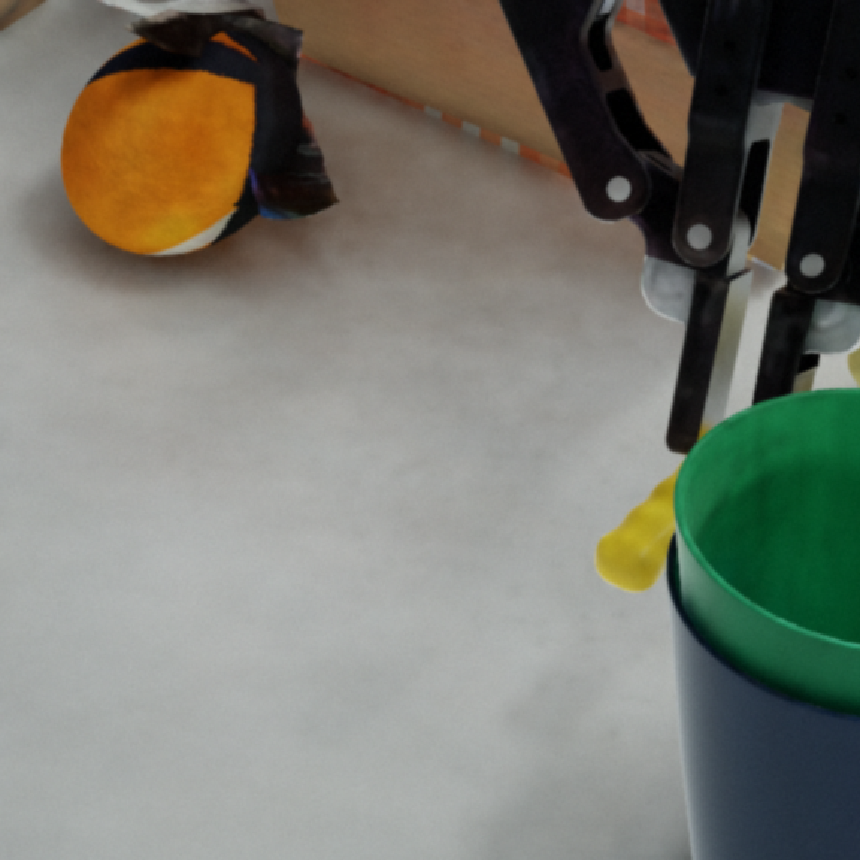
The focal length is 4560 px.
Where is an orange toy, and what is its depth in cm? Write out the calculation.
Location: (200, 109)
Edges: (62, 144), (298, 92)
Apparent span = √((298 - 62)² + (144 - 92)²) = 242 px
Physical span ≈ 5.5 cm
Depth = focal length × physical span / apparent span = 4560 × 5.5 / 242 = 103.6 cm
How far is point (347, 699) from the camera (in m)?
0.94
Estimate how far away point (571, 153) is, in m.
0.92
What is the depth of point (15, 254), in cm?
104.6
